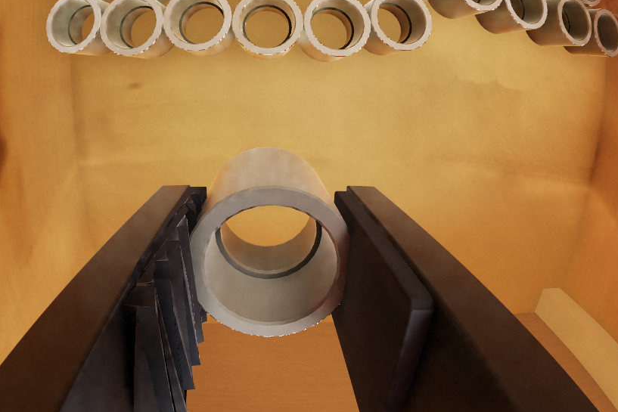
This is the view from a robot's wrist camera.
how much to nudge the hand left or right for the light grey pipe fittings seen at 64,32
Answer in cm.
Left by 10.4 centimeters
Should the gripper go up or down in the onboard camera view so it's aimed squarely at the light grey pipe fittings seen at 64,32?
Up
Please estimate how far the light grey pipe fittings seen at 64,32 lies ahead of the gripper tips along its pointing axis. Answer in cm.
Roughly 11.0 centimeters
